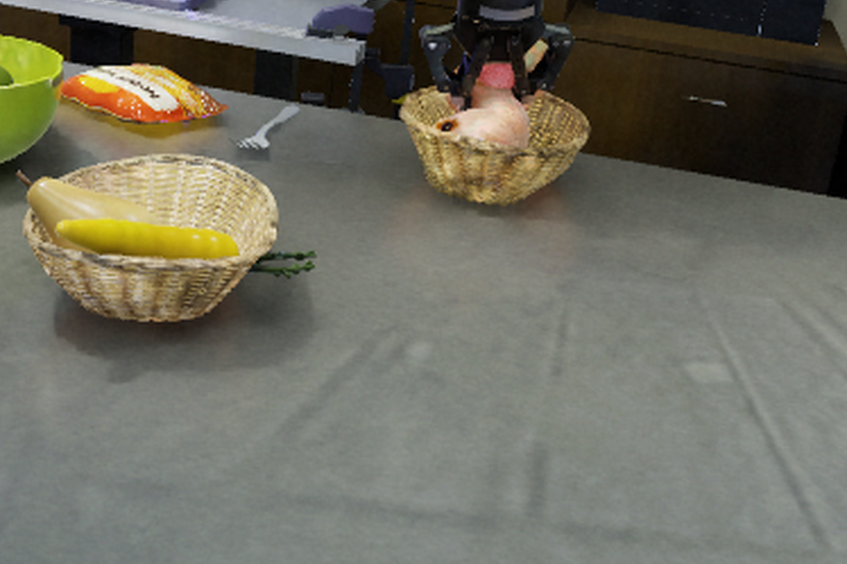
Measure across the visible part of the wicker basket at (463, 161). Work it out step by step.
Real span ≈ 14.5 cm
Edge pixels: (414, 142), (577, 152)
Span in pixels = √((577 − 414)² + (152 − 142)²) = 163 px
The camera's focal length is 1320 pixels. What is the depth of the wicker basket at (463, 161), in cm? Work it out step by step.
Distance from the camera = focal length × real span / span in pixels = 1320 × 14.5 / 163 = 117.4 cm
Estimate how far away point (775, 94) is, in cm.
281.5
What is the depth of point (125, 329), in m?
0.870
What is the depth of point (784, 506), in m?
0.759
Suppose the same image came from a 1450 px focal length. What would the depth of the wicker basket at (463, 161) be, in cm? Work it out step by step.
Distance from the camera = focal length × real span / span in pixels = 1450 × 14.5 / 163 = 129.0 cm
